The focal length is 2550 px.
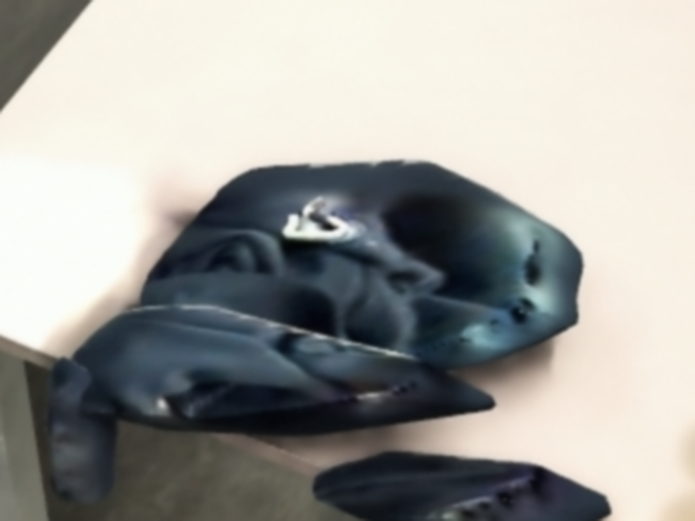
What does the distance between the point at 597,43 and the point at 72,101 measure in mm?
521

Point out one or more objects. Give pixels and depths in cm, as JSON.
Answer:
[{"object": "dark blue jacket", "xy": [279, 301], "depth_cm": 224.6}]

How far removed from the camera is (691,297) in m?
2.32

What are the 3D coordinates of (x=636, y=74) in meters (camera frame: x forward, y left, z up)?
(2.506, -0.283, 0.182)

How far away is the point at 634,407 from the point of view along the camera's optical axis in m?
2.24

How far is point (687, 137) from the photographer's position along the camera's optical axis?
8.039 ft

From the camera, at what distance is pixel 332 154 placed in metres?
2.44

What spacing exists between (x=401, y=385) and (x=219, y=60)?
0.54m

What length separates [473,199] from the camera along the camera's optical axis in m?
2.29

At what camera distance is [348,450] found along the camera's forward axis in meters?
2.21

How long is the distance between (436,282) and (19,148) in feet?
1.53

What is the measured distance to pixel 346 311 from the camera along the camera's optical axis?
221.6 cm

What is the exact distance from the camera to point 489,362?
227.0 centimetres

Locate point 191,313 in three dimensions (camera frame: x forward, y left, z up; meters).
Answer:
(2.251, 0.138, -0.047)
